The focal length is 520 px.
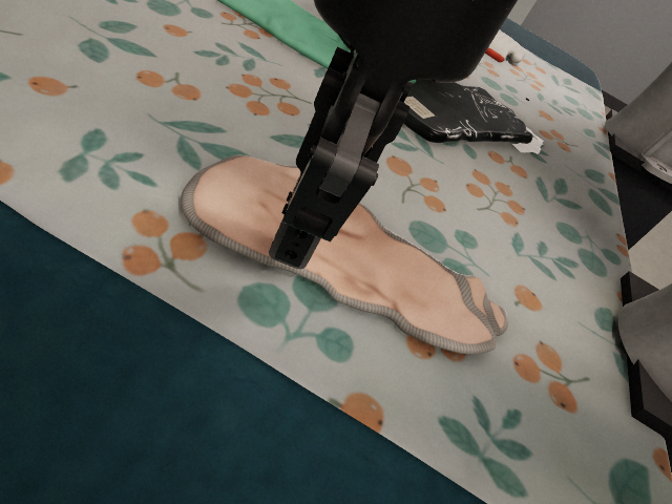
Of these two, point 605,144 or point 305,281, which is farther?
point 605,144

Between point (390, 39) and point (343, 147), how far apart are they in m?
0.041

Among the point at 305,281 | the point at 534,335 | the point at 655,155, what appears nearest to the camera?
the point at 305,281

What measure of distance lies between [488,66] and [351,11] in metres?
0.673

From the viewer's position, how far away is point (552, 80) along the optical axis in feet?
2.899

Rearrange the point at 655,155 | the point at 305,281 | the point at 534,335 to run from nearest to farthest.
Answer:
the point at 305,281, the point at 534,335, the point at 655,155

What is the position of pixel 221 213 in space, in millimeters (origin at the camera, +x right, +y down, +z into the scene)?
(-71, -24, 320)

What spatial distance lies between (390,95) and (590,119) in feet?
2.409

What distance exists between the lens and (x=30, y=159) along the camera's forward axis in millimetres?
299

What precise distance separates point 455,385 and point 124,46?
363 millimetres

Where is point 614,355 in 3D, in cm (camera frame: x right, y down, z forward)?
(21.1, 7.8, 39.5)

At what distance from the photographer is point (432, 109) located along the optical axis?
1.816 feet

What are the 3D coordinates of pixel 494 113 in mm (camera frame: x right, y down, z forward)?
(188, -164, 620)

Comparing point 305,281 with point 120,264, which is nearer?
point 120,264

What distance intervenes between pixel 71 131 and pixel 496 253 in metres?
0.324

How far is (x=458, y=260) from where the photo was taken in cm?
39.9

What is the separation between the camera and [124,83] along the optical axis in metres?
0.387

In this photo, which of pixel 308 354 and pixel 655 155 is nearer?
pixel 308 354

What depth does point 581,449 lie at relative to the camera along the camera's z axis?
0.313 m

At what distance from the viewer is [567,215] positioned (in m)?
0.533

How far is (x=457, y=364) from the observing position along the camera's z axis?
1.053 feet

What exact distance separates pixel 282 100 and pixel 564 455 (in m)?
0.351

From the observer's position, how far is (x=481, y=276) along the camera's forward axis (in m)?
0.397
